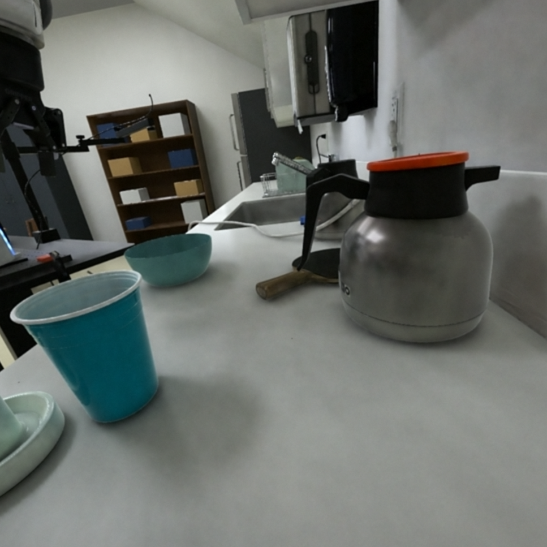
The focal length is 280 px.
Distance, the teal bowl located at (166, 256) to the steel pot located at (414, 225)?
39.3 centimeters
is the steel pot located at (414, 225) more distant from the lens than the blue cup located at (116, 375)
yes
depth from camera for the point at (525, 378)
24.3 centimeters
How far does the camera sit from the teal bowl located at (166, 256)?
49.7 centimeters
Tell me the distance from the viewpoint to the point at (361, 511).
16.9 centimeters
